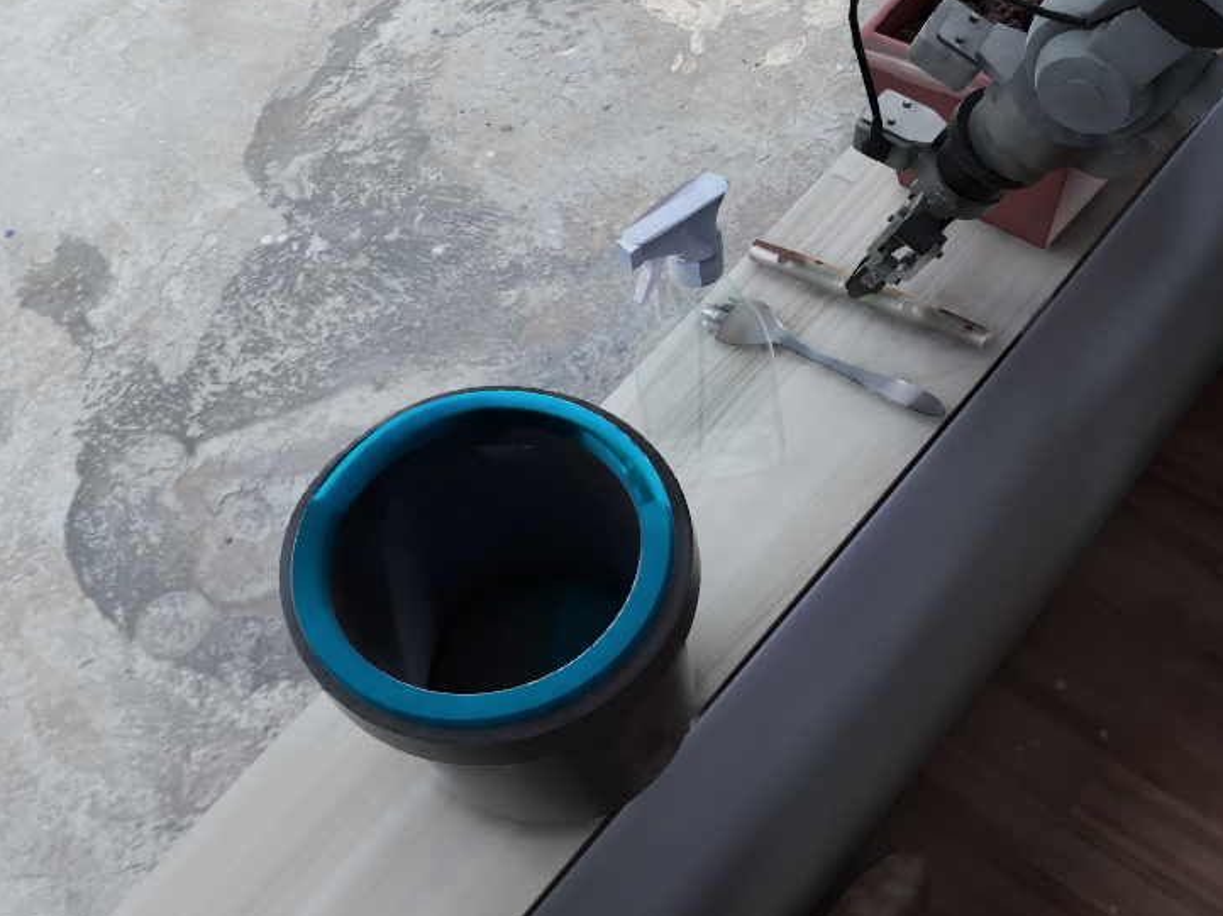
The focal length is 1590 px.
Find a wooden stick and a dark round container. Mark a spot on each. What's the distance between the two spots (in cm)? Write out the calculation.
Wooden stick: at (795, 263), depth ≈ 121.0 cm
Dark round container: at (520, 635), depth ≈ 105.0 cm
Gap in the image plane ≈ 33.5 cm
Depth gap = 121.0 - 105.0 = 16.0 cm
Straight-line distance = sqrt(gap in the image plane^2 + depth gap^2) = sqrt(33.5^2 + 16.0^2) = 37.1 cm
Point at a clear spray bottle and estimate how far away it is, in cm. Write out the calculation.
Location: (695, 420)
Edge pixels: (636, 385), (775, 366)
Apparent size = sqrt((775 - 636)^2 + (385 - 366)^2) = 140 px
Actual size ≈ 9.1 cm
Distance = focal length * actual size / apparent size = 1590 * 9.1 / 140 = 103.3 cm
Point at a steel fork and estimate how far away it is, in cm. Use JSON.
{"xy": [893, 386], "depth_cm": 114.1}
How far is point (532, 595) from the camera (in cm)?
106.7
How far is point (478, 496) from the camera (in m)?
1.01
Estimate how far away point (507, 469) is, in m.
1.00
